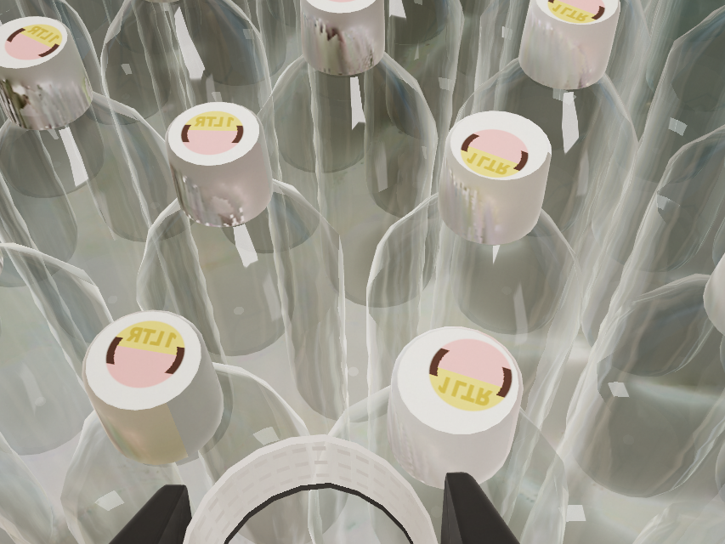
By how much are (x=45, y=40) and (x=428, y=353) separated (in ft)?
0.547

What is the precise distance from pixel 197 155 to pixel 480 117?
7.8 centimetres

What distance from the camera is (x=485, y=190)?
21.7cm

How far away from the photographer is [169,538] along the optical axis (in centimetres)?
9.9

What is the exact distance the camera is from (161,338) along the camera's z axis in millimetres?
192

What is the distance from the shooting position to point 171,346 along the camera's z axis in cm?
19.1

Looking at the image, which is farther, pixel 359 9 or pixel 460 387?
pixel 359 9

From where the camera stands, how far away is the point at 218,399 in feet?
0.662

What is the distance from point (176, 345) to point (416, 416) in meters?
0.058

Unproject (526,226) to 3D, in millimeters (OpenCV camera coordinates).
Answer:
(45, -12, 232)

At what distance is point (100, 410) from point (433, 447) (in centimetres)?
7.3

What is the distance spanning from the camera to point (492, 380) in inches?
7.02

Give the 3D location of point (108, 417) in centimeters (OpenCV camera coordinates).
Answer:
(-5.6, 3.2, 18.6)

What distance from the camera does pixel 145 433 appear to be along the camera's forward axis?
0.187 meters

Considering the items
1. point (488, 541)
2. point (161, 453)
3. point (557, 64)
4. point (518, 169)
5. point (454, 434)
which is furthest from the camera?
point (557, 64)

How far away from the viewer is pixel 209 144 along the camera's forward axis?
0.235 meters

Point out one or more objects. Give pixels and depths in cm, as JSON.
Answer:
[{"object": "white ring", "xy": [218, 511], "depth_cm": 10.8}]

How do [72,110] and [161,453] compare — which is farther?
[72,110]
